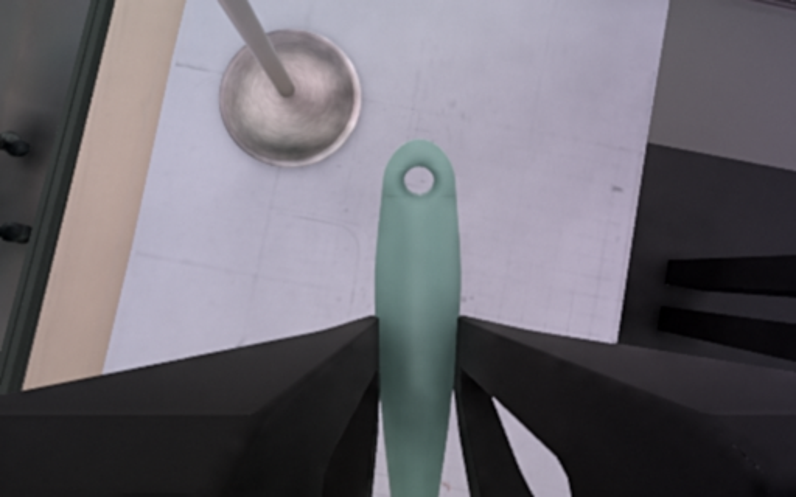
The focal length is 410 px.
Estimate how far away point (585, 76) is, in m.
0.432
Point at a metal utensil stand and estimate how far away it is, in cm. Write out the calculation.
Location: (305, 101)
Edges: (220, 84), (359, 82)
Size in the image = sqrt((359 - 220)^2 + (84 - 82)^2) = 139 px
Actual size: about 14.4 cm
Depth = focal length * actual size / size in the image = 410 * 14.4 / 139 = 42.5 cm
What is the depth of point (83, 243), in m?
0.437
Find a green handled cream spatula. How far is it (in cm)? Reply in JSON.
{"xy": [417, 325], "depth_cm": 8.6}
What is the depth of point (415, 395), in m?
0.091
